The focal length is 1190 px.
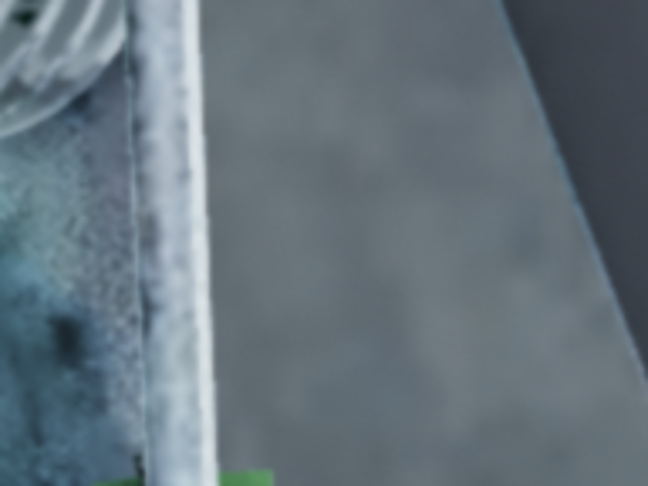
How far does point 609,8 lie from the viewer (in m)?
0.323

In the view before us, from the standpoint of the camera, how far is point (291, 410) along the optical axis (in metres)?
0.446

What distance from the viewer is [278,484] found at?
1.470ft

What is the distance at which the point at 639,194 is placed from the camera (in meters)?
0.364

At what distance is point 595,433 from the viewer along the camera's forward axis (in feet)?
1.473

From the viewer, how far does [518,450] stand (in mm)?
449

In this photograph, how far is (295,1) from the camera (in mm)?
433

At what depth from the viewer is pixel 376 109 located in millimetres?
437
